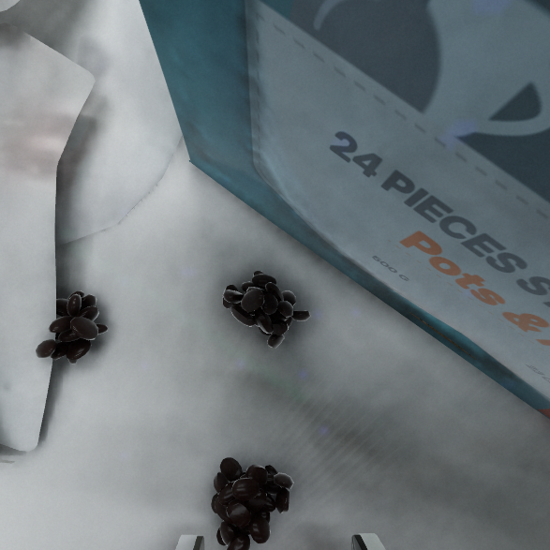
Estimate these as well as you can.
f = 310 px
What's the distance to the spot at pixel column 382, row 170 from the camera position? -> Roughly 6.9 centimeters.
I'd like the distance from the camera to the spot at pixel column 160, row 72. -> That's 13.7 centimeters.
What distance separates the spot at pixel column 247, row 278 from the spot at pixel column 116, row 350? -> About 6.2 centimeters apart.
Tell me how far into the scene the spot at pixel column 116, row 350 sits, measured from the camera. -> It's about 11.8 centimeters away.
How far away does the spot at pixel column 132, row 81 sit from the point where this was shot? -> Around 13.6 centimeters.
